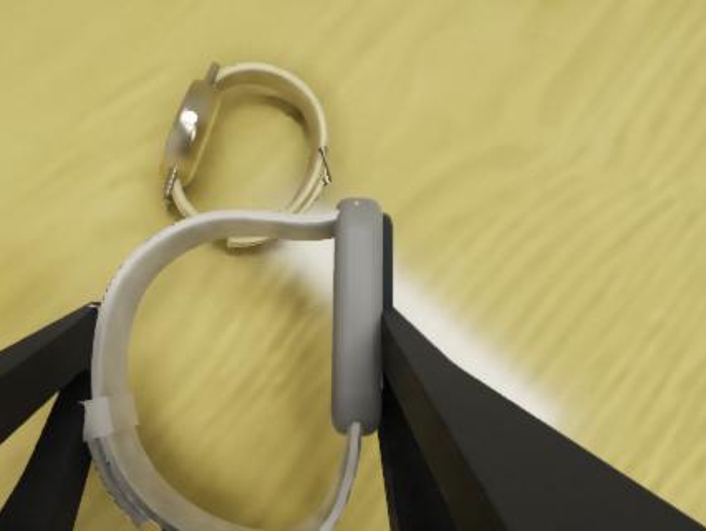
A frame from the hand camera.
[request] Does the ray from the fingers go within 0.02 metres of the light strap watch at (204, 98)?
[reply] No
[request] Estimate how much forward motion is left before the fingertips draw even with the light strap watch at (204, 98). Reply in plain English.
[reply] The approach depth from the fingertips to the light strap watch at (204, 98) is about 5.7 centimetres.
